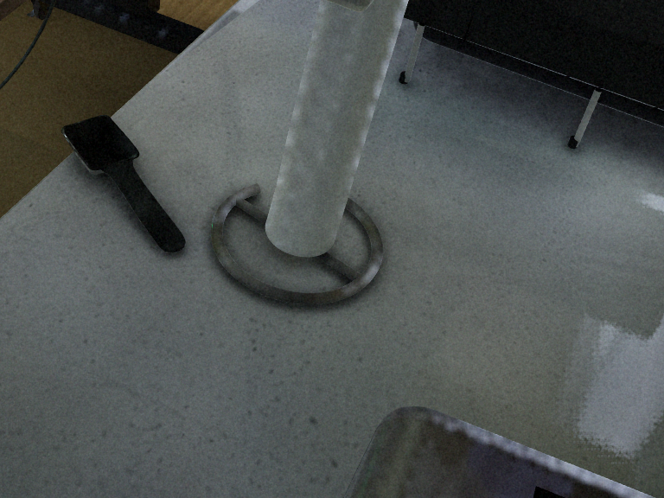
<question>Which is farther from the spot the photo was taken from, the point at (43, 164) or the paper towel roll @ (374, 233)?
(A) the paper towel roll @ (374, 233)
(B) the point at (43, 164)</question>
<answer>B</answer>
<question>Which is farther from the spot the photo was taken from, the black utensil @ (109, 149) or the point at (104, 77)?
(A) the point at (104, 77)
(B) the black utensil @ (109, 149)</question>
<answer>A</answer>
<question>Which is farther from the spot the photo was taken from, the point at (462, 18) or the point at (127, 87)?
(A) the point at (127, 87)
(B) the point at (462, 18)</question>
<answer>A</answer>
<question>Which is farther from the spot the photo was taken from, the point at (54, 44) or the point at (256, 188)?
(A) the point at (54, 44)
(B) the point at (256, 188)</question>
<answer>A</answer>
